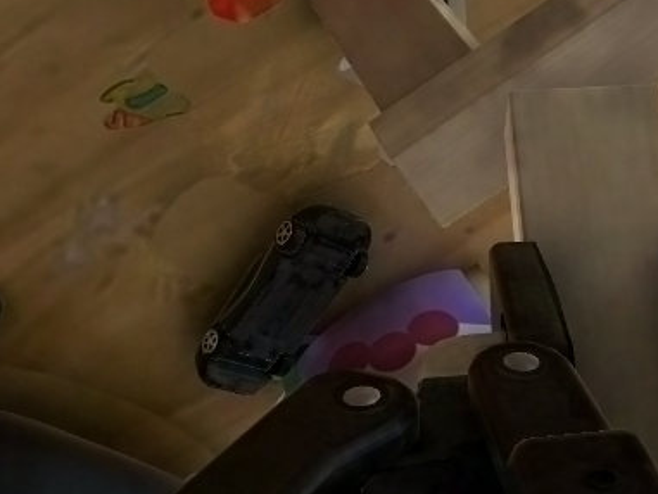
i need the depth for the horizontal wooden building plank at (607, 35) Around 0.213 meters
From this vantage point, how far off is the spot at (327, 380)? Around 0.124 meters
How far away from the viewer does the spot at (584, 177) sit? Around 0.171 meters
